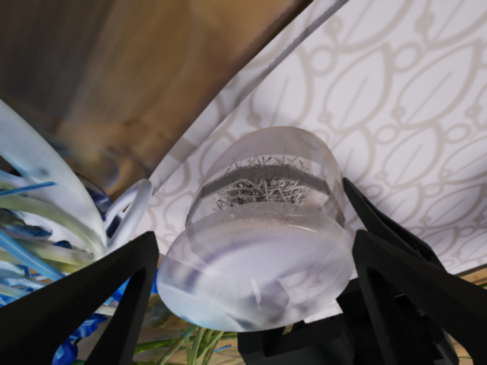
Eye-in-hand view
How far ahead along the tool axis is the patterned paper sheet seen at (307, 26) from the TCP in cm? Just the number.
=> 5.7
In the wrist image, what vertical offset does the patterned paper sheet seen at (307, 26) have from the end effector's pointing axis in cm? Just the number. Count down as positive.
=> -8.4
